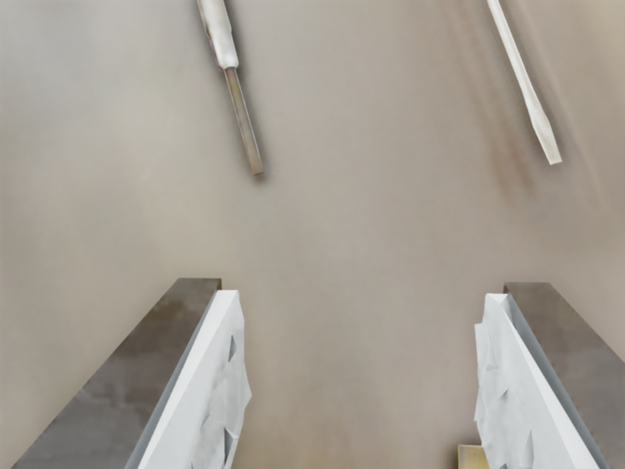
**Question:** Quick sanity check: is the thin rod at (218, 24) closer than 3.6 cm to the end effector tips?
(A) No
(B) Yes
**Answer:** A

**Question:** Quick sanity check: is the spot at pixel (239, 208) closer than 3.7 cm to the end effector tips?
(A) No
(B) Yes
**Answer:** A

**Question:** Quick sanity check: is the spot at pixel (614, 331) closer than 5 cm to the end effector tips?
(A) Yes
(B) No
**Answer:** B

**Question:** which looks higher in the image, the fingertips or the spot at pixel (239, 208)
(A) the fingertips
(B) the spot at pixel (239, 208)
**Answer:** B

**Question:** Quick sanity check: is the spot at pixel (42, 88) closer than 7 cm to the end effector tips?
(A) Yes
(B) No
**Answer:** B

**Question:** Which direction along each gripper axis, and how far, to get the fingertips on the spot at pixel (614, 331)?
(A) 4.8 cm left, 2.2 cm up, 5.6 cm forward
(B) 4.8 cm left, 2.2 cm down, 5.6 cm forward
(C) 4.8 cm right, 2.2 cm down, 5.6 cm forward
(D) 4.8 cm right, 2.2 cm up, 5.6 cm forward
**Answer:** C

